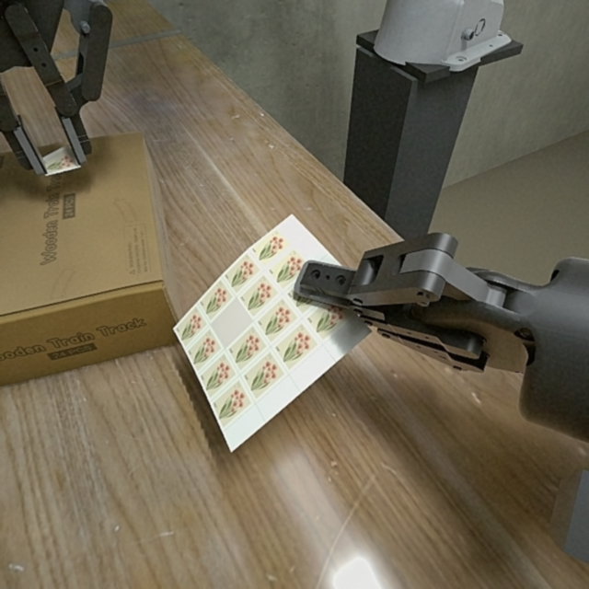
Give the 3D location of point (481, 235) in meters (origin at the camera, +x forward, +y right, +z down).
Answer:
(1.708, 0.732, -0.232)

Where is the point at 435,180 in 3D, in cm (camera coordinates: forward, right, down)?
(84.8, 27.4, -22.1)

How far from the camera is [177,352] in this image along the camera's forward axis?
0.340m

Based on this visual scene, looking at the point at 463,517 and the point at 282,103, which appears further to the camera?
the point at 282,103

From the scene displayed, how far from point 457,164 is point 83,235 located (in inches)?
70.71

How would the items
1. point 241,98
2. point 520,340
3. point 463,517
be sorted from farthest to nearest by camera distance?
point 241,98 → point 463,517 → point 520,340

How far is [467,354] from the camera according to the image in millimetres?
195

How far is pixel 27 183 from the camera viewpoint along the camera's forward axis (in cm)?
36.2

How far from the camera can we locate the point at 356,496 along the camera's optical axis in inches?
10.69

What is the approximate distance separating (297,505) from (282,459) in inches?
1.16

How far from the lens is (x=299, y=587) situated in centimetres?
24.1

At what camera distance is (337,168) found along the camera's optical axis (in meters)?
1.491

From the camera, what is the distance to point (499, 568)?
24.7 centimetres

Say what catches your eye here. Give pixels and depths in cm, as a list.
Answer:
- postage stamp (62,157): 33.0 cm

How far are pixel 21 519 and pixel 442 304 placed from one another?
274mm

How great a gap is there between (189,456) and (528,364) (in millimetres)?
214

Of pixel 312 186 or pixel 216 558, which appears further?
pixel 312 186

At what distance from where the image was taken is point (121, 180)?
0.363 meters
